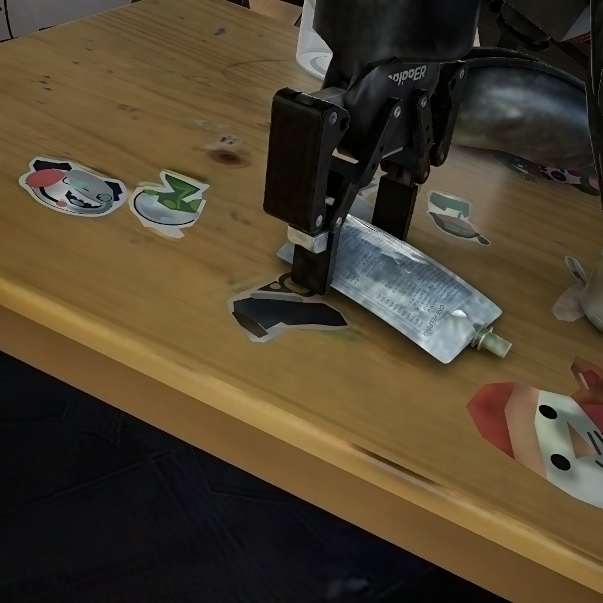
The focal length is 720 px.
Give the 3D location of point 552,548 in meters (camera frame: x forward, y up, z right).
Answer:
(0.280, -0.097, 0.098)

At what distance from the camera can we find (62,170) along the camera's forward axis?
1.331 ft

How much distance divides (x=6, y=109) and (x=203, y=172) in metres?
0.129

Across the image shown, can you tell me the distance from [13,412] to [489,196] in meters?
0.698

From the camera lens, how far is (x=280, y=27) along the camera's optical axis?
708 millimetres

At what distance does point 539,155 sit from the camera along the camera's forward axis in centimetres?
54.8

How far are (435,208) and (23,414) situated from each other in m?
0.678

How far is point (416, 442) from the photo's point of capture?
0.997 ft

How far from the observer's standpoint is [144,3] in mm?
667

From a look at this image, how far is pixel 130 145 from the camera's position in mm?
448

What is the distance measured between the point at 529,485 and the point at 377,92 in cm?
18.3

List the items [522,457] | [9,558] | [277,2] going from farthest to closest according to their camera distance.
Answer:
[277,2] → [9,558] → [522,457]

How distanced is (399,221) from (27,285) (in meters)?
0.206

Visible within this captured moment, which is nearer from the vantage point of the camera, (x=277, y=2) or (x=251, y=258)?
(x=251, y=258)

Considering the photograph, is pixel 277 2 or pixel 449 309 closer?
pixel 449 309

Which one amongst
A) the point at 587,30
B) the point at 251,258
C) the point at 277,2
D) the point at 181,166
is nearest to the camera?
the point at 587,30

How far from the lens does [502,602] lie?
2.910 ft

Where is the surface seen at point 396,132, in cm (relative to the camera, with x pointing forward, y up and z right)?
(35.5, 8.4, 4.7)

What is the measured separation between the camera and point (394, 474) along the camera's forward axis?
0.291m

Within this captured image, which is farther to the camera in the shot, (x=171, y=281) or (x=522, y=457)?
(x=171, y=281)

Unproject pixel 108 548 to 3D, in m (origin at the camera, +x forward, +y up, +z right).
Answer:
(0.818, -0.282, -0.220)

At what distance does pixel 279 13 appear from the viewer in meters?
1.629

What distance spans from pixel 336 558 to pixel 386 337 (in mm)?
602
